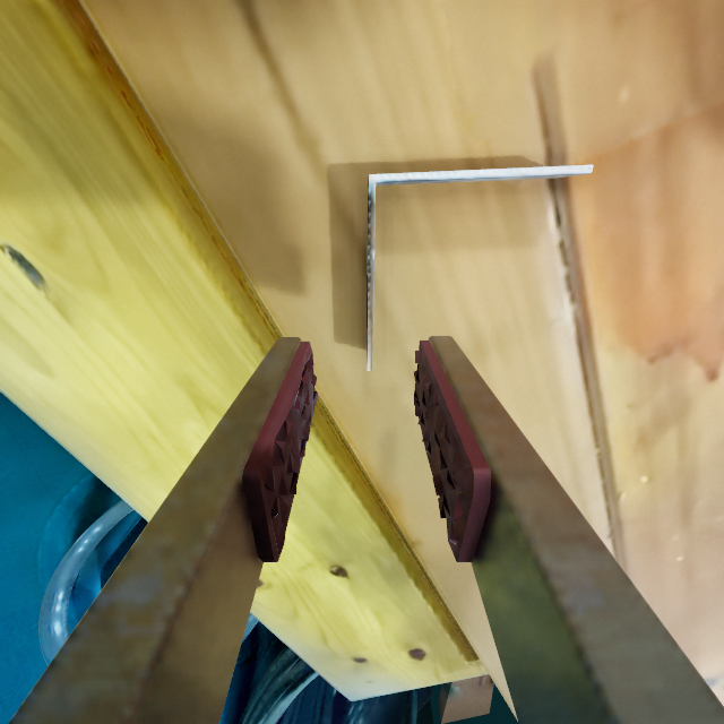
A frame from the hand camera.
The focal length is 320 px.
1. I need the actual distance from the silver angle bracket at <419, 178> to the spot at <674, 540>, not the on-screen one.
25.3 cm
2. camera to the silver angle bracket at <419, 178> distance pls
9.1 cm
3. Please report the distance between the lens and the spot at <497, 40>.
9.3 cm
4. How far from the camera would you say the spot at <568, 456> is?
16.3 cm
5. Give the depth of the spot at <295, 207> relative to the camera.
11.3 cm
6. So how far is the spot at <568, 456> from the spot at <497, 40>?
17.0 cm
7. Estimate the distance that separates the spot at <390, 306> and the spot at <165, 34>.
10.5 cm
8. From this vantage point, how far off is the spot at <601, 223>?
11.4 cm
